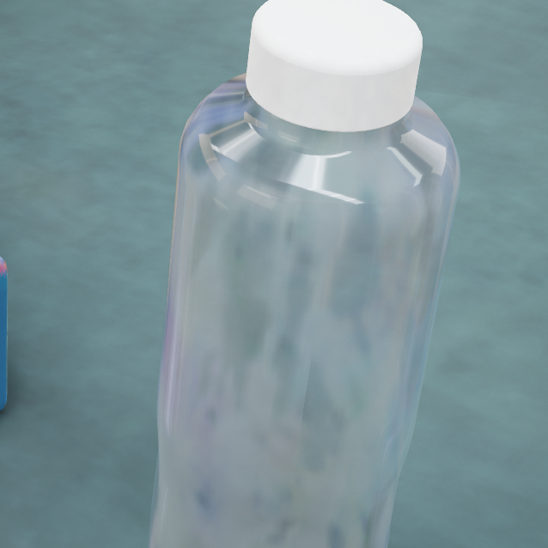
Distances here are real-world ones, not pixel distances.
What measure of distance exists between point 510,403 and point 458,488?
45 mm

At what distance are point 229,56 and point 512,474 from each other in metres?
0.25

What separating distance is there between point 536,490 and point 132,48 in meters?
0.28

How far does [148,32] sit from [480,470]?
273 mm

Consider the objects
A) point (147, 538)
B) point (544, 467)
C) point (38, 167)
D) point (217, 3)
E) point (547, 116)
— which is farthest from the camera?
point (217, 3)

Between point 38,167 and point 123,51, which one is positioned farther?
point 123,51

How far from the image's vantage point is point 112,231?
2.020 ft

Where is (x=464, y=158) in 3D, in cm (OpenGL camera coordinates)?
(6.9, 4.2, -67.8)

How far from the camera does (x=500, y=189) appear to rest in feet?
2.18

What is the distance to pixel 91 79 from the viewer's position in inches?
27.49

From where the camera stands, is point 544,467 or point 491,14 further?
point 491,14

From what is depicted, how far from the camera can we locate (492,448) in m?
0.54

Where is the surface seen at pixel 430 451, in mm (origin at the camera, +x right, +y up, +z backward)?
(45, -51, -539)

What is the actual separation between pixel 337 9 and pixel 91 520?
0.19 m

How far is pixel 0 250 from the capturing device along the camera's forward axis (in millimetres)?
600

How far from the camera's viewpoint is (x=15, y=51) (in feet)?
2.33

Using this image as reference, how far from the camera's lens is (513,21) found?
77.5 centimetres

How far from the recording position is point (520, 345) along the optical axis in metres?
0.59

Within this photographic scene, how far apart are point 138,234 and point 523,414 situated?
14.3cm

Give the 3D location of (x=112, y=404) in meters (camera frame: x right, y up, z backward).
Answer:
(-0.047, -0.038, -0.542)

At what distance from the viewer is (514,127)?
701 mm

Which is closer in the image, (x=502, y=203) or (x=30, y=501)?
(x=30, y=501)

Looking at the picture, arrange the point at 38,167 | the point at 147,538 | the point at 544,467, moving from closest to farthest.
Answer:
the point at 147,538, the point at 544,467, the point at 38,167
